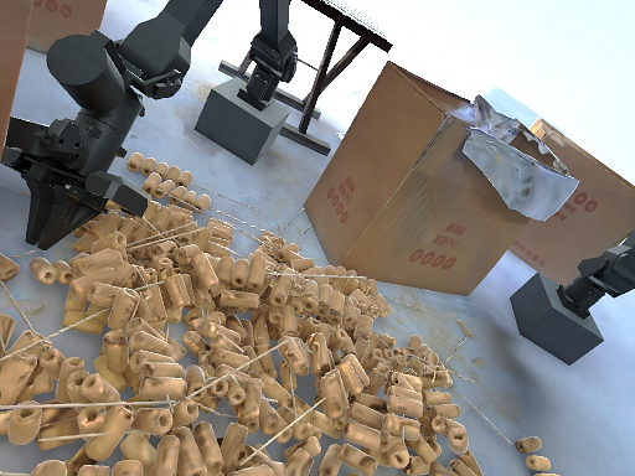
Where along the depth axis is the liner bag at pixel [515, 179], counting from the camera?
757mm

The open brown cardboard box at pixel [459, 215] is how far from the camera?
818mm

For this image, is the skewer at pixel [9, 270] less than 240mm away from the camera? Reply YES or NO.
NO

How far back from the lens is point [97, 60]?
453mm

Which is nearer to the camera, would you say: point [562, 198] or point [65, 309]?
point [65, 309]

